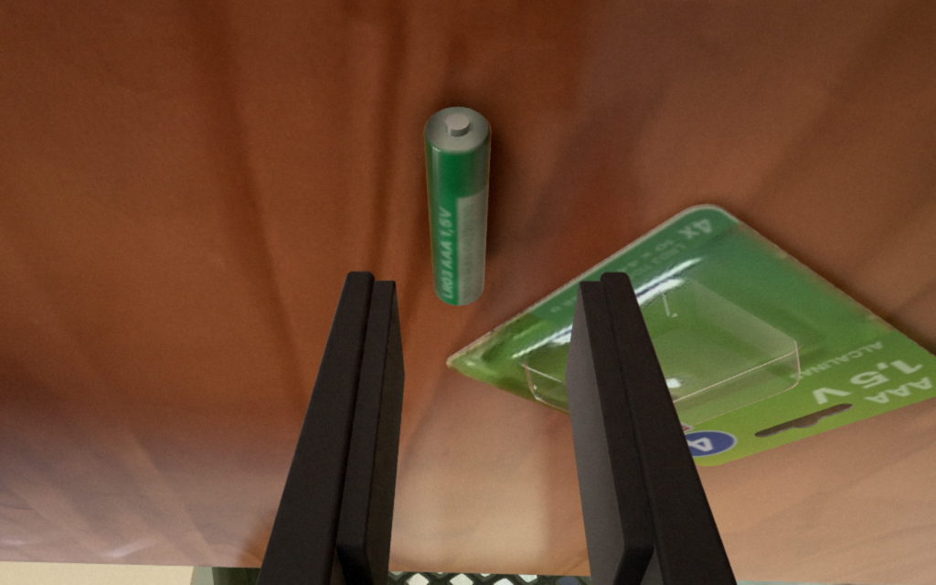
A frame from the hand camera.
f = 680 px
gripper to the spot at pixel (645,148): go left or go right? Right
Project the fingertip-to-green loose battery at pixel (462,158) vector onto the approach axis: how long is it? ~1.4 cm
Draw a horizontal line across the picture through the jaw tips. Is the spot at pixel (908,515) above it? No
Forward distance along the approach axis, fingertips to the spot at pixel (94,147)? ~2.6 cm
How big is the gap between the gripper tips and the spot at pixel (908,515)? ~29.5 cm
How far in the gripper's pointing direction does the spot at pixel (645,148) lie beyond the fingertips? ~2.6 cm
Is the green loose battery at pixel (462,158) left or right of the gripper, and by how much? Left: 0.4 cm
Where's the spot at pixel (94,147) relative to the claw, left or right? Left
